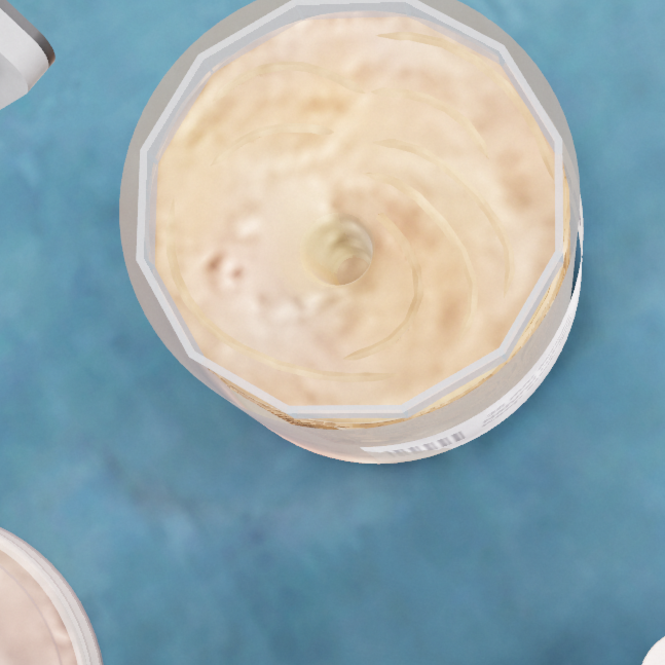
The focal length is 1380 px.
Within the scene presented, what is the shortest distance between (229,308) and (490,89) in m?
0.063

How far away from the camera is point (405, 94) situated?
257 mm

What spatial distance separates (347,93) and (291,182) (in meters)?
0.020

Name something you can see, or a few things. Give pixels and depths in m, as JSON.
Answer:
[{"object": "round jar", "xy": [187, 88], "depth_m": 0.258}]

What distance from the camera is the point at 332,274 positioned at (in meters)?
0.279

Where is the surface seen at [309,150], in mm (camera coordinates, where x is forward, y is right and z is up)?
(259, -4, 34)

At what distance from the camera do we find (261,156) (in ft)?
0.853

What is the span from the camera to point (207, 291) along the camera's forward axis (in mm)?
257

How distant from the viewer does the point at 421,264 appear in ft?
0.824

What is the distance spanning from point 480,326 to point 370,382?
2.2 cm

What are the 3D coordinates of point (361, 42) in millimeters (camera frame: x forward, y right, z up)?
(261, 6, 54)

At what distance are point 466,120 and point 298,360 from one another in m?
0.054

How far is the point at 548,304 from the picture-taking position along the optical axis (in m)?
0.254

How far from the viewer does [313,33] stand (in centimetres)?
26.2

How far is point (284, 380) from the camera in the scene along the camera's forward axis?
252 millimetres
